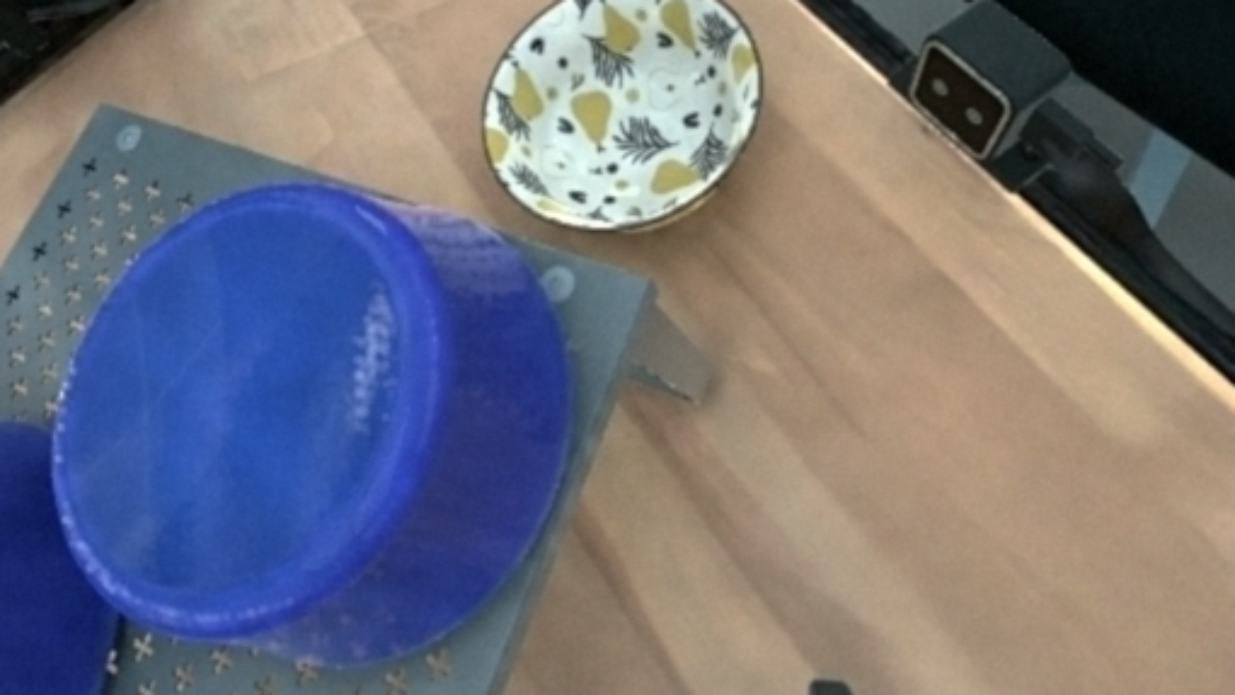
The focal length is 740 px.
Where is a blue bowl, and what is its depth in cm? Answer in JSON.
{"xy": [240, 497], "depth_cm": 14.5}
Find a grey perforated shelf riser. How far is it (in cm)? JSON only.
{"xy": [630, 318], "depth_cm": 18.8}
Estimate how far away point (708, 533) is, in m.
0.29
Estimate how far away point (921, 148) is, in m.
0.32
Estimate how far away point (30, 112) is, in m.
0.48
